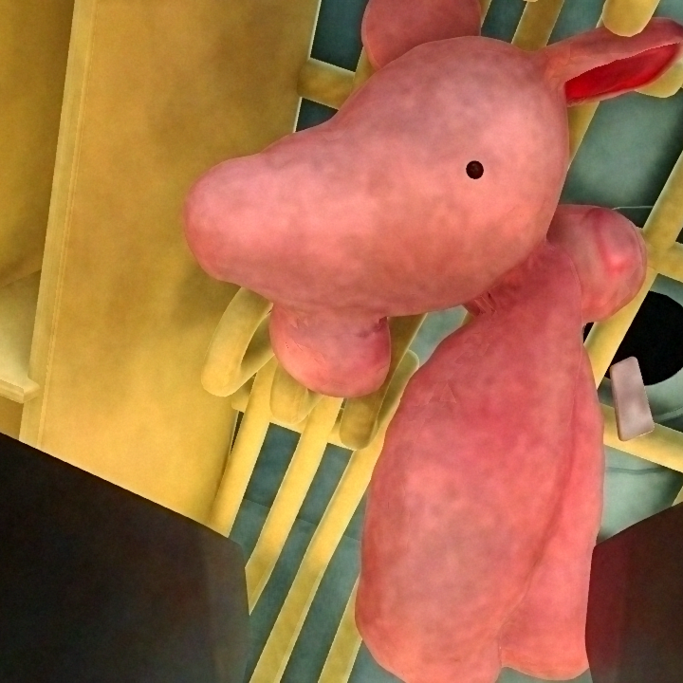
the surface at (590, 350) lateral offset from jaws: 1.0 in right.
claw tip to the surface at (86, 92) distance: 2.1 in.
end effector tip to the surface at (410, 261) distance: 1.2 in.
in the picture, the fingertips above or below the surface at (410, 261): Below.
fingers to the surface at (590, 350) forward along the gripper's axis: 2.4 in.
